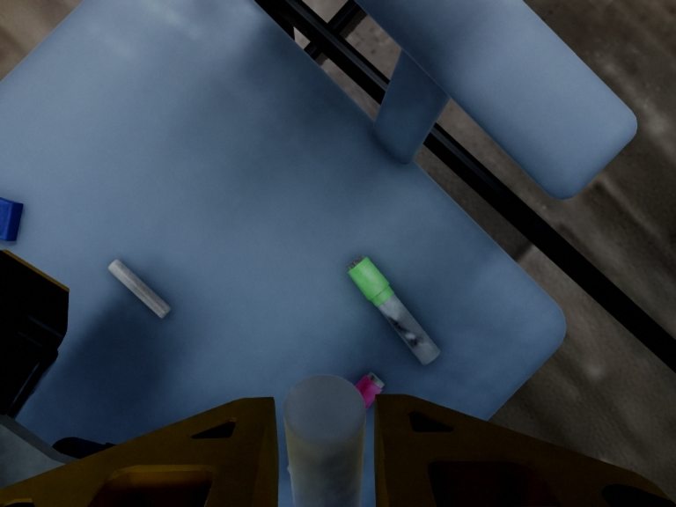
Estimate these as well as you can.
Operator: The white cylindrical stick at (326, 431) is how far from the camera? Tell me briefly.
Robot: Roughly 8 centimeters.
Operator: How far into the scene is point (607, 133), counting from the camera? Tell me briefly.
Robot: About 32 centimeters from the camera.
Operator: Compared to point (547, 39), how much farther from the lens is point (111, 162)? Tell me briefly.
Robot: Just about 17 centimeters.
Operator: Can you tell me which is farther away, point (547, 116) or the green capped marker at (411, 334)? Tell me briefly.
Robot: The green capped marker at (411, 334), I'd say.
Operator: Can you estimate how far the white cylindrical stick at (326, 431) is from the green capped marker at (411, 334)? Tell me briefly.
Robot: Close to 41 centimeters.
